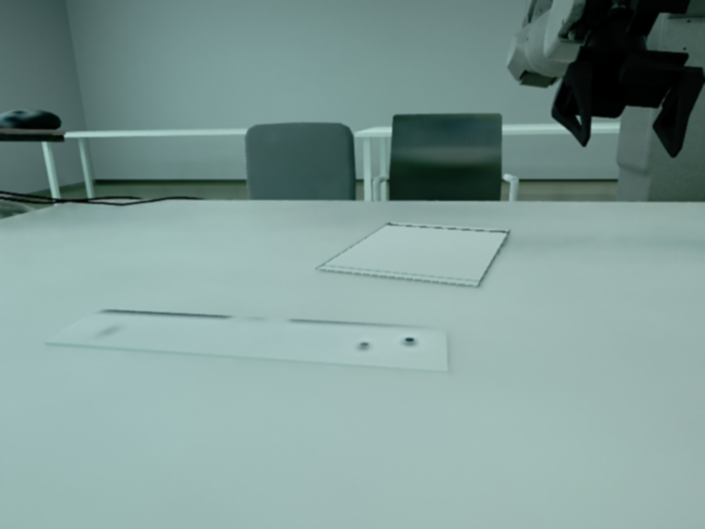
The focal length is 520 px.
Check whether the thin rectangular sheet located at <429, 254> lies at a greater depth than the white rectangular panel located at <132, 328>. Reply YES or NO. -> YES.
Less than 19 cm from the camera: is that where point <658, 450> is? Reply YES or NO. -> NO.
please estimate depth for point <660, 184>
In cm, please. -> 98.6 cm.
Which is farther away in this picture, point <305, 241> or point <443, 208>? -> Point <443, 208>.
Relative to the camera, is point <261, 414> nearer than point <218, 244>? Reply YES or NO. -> YES.
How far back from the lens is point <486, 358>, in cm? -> 34.9 cm.
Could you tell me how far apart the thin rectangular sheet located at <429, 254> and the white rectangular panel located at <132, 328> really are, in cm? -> 32.5 cm.
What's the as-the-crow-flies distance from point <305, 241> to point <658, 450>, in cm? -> 48.3 cm.
